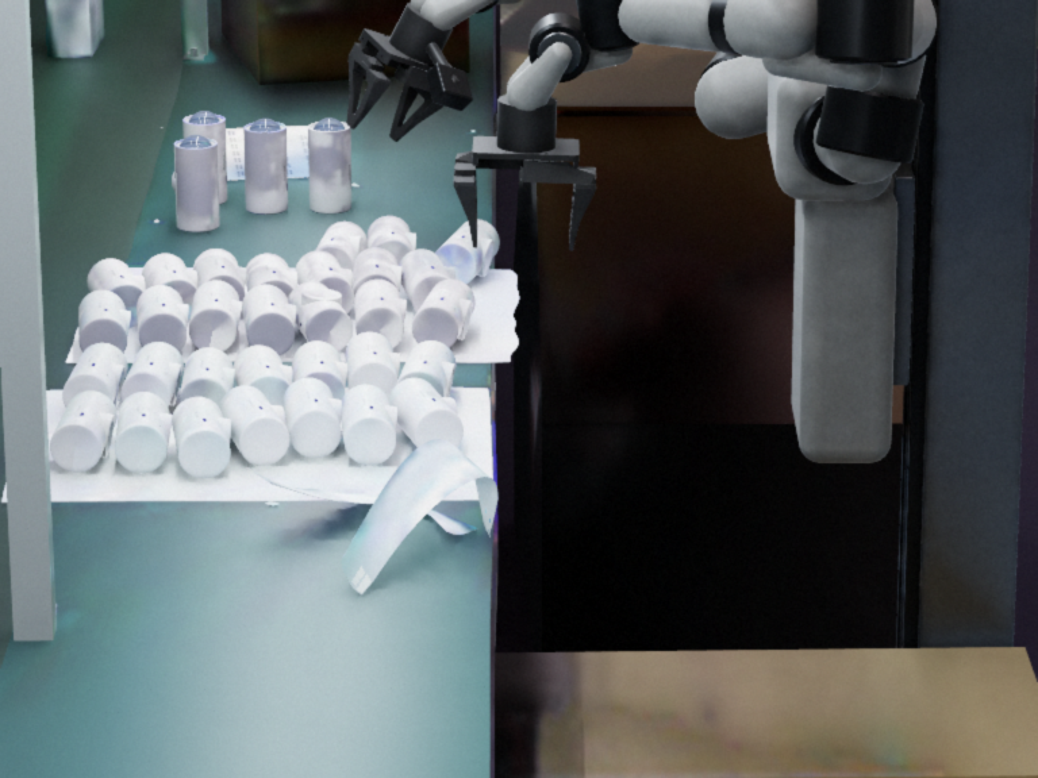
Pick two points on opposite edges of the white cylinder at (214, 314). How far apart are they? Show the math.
True size ≈ 4.8 cm
Edge pixels: (191, 311), (239, 319)
Size in pixels = √((239 − 191)² + (319 − 311)²) = 49 px
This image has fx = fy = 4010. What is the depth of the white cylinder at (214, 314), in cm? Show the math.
Distance from the camera = focal length × true size / size in pixels = 4010 × 4.8 / 49 = 392.8 cm
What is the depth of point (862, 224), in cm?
398.8
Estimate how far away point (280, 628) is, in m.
3.325
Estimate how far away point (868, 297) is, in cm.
401.2
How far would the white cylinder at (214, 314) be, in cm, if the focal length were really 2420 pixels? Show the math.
Distance from the camera = focal length × true size / size in pixels = 2420 × 4.8 / 49 = 237.1 cm
